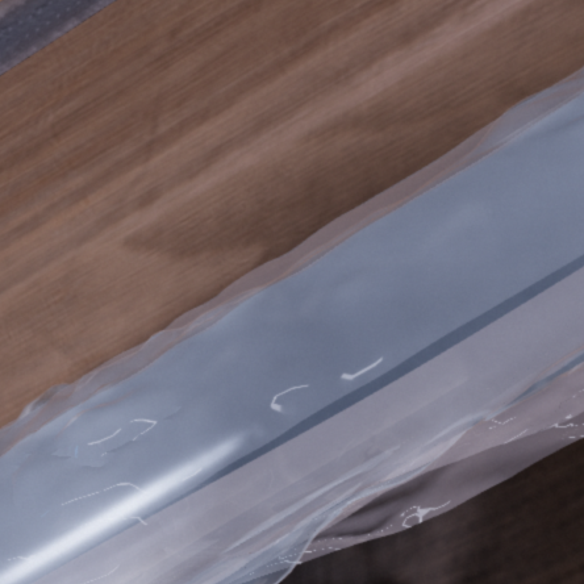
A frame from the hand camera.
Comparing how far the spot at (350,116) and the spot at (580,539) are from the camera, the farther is the spot at (350,116).
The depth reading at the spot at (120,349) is 0.128 meters.
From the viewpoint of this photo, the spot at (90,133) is 0.142 meters away.
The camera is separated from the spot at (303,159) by 0.133 meters.
